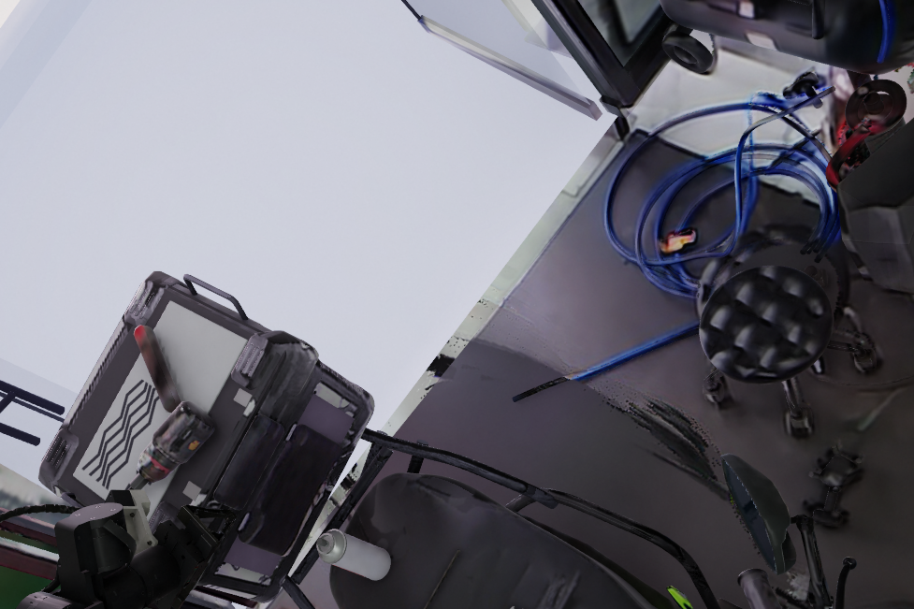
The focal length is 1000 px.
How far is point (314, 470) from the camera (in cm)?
157.8
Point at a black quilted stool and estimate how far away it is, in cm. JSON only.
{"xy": [764, 339], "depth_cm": 205.6}
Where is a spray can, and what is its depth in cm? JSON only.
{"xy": [351, 551], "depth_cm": 150.3}
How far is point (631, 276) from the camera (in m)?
2.519
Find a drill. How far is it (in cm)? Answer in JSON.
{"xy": [174, 434], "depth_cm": 143.0}
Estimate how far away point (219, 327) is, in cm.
154.5
